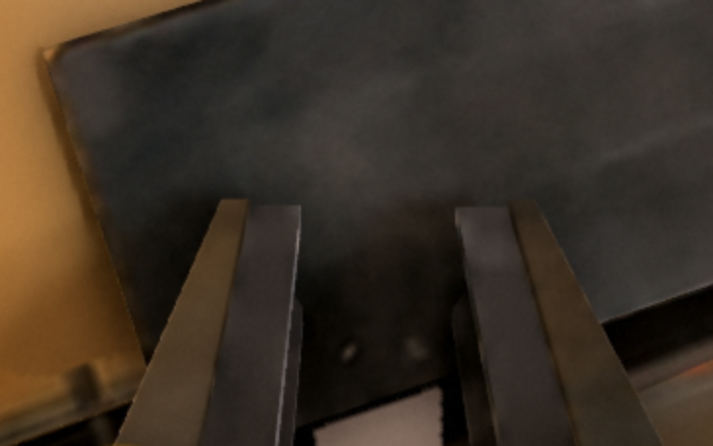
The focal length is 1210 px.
Q1. Find the distance between the spot at (362, 218) and the camera. Round it.
A1. About 20 cm.

Q2. Depth to the spot at (403, 401), please. Round it.
A2. About 19 cm.

Q3. Which is nearer to us in this shot, the spot at (256, 331) or the spot at (516, 67)?
A3. The spot at (256, 331).

Q4. Compute the depth of the spot at (706, 90) in camera coordinates. Round it.
A4. About 21 cm.

Q5. Give me the direct distance from the spot at (372, 376) to the spot at (516, 67). Round it.
A5. About 6 cm.

Q6. Range to the spot at (403, 161)? Round it.
A6. About 20 cm.

